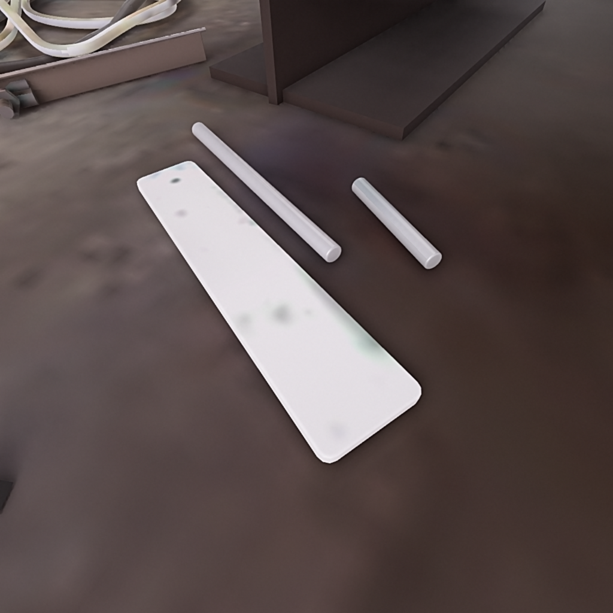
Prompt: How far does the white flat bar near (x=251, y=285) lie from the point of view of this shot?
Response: 179 millimeters

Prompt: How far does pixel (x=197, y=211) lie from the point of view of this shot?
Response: 215 millimeters

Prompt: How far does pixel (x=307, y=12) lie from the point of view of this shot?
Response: 293 millimeters

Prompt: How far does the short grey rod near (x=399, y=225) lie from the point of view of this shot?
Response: 200 millimeters

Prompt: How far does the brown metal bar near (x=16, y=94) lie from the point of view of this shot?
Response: 300 millimeters

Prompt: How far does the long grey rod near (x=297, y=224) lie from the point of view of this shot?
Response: 203 millimeters

